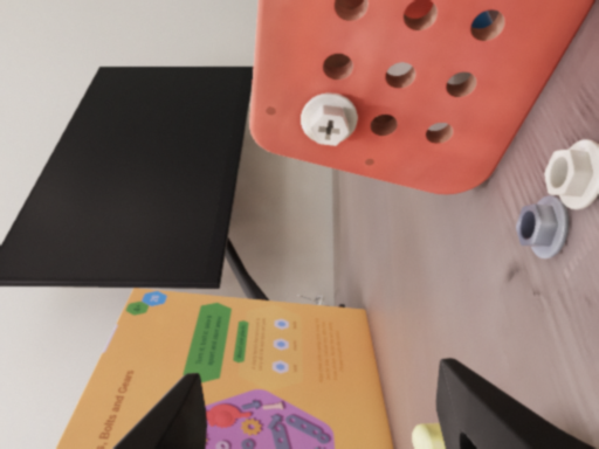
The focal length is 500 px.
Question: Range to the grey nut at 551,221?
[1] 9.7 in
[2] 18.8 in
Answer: 1

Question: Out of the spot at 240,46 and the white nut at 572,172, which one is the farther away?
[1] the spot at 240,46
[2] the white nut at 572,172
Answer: 1

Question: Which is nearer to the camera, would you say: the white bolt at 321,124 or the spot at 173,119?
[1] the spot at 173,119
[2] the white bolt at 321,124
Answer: 2

